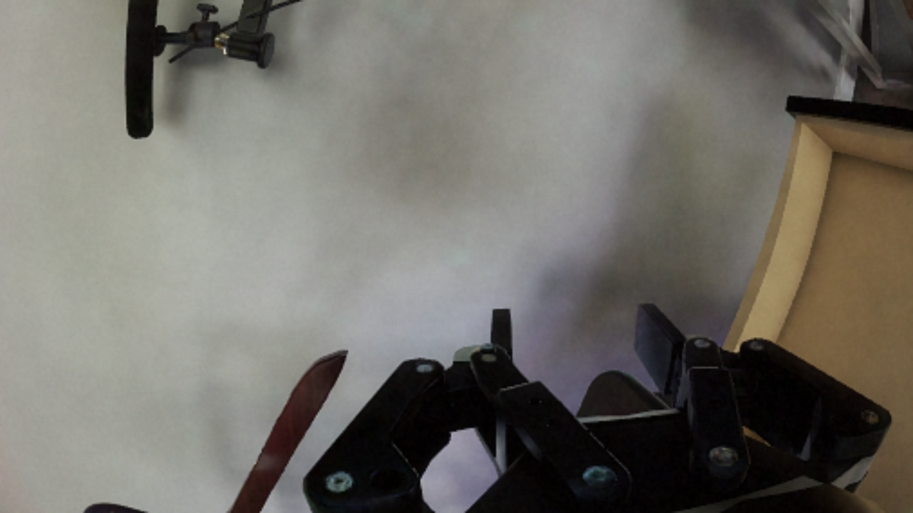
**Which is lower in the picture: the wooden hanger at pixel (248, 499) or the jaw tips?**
the wooden hanger at pixel (248, 499)

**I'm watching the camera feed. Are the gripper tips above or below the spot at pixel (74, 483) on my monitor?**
above

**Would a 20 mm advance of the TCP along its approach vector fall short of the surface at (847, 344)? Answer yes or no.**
yes

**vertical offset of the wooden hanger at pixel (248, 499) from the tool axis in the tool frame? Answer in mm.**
149 mm down

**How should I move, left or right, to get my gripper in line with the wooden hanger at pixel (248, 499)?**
left

